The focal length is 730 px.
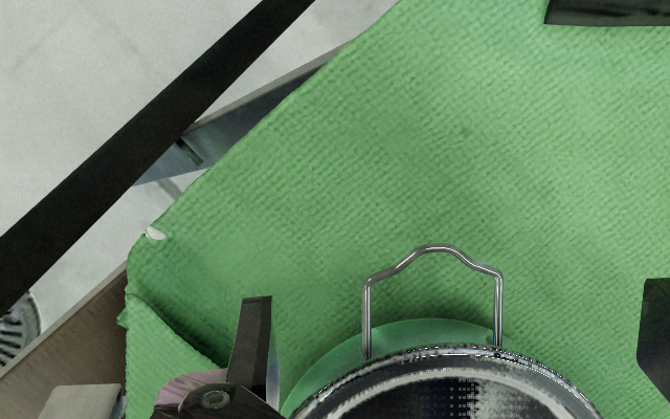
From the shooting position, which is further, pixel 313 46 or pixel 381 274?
pixel 313 46

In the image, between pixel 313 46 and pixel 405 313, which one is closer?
pixel 405 313

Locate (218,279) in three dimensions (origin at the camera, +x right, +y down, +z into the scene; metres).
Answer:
(-0.032, 0.019, 0.201)

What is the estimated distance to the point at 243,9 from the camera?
0.864 meters

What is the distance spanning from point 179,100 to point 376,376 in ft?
1.197

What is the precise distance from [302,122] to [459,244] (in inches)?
2.19

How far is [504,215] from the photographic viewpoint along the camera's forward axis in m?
0.201

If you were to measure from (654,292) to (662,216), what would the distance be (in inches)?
2.32

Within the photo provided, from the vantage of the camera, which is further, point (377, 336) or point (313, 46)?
point (313, 46)

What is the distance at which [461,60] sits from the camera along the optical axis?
185 millimetres

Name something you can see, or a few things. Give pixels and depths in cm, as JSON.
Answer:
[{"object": "silver pot", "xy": [319, 375], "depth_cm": 19.6}]

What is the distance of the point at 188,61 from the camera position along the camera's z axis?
880 mm

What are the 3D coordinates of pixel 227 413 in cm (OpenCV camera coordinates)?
(-1.6, 3.0, 10.9)

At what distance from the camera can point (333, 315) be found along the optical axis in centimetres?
20.9

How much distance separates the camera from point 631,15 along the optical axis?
179 mm

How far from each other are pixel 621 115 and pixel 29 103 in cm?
83.2

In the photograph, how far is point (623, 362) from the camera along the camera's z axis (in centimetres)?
21.9

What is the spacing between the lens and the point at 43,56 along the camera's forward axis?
2.853ft
